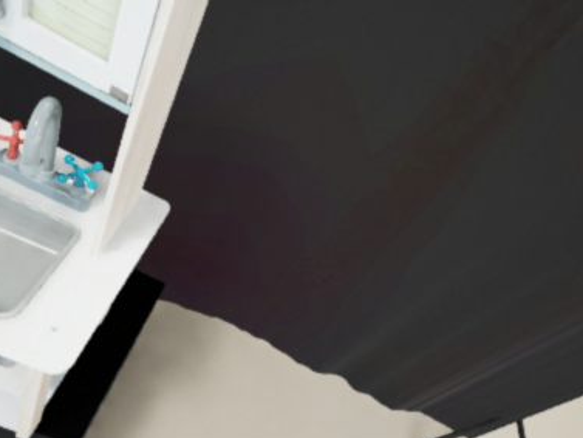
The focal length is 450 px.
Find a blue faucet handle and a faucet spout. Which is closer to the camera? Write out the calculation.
Blue faucet handle: at (98, 167), depth ≈ 60.0 cm
Faucet spout: at (47, 107), depth ≈ 48.3 cm
Depths: 48.3 < 60.0
Answer: faucet spout
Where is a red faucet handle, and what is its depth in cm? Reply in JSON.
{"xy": [17, 124], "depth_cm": 57.7}
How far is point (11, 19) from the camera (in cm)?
38.3
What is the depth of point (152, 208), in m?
0.681
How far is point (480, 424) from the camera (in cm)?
158.4
